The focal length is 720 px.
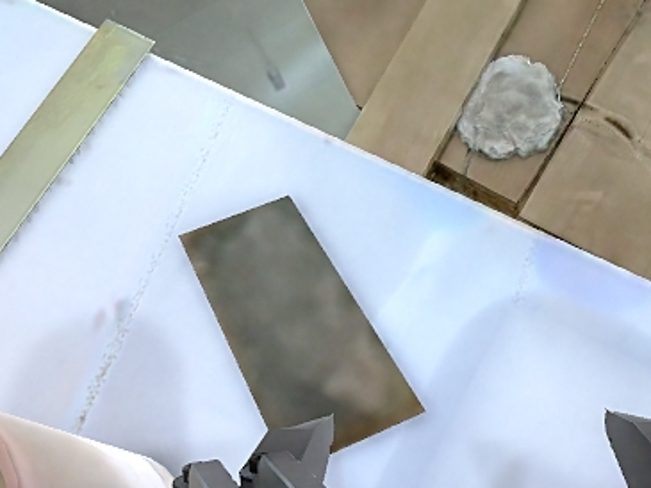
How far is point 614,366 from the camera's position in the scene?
269 mm

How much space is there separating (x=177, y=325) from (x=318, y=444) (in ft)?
0.487

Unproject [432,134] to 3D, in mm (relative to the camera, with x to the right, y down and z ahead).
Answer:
(173, -174, 1141)

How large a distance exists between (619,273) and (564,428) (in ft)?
0.219

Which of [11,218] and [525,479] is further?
[11,218]

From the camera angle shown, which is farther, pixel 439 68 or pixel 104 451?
pixel 439 68

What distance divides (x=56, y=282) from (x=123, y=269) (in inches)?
1.24

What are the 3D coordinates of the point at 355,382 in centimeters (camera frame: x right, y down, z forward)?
(1.3, 5.6, 29.4)

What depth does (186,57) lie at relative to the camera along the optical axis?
1253mm

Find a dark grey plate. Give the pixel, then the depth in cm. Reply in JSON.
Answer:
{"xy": [293, 382], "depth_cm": 30.2}

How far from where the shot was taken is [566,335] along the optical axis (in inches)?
10.94

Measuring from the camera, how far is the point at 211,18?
122.9 centimetres

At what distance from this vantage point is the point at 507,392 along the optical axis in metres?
0.278

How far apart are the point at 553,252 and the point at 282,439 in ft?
0.513

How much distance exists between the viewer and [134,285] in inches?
13.33

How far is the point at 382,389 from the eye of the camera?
0.952ft

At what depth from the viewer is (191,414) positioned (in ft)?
1.024

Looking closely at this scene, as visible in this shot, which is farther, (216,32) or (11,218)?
(216,32)

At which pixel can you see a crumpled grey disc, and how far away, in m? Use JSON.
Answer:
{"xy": [528, 98], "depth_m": 1.091}
